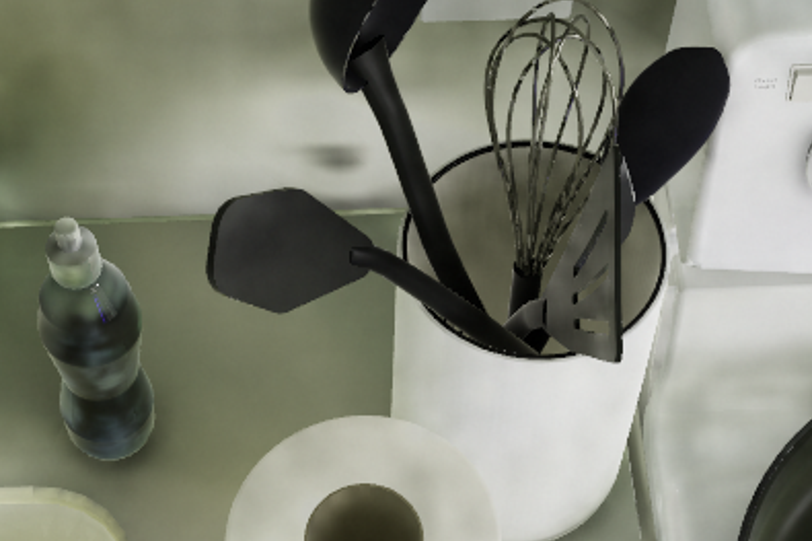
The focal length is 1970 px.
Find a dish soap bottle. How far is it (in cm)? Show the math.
Location: (109, 330)
Edge pixels: (43, 346), (141, 331)
Span in pixels = sqrt((141 - 43)^2 + (346 - 331)^2) = 99 px
Physical span ≈ 4.5 cm
Distance = focal length * physical span / span in pixels = 1970 * 4.5 / 99 = 89.5 cm
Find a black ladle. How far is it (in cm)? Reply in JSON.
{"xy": [354, 7], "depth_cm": 73.3}
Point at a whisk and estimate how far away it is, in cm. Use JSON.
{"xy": [523, 278], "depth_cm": 88.6}
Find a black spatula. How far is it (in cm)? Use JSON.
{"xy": [276, 262], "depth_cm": 72.3}
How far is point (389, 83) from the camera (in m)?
0.807
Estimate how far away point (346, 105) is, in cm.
99.1
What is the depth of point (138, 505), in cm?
97.0
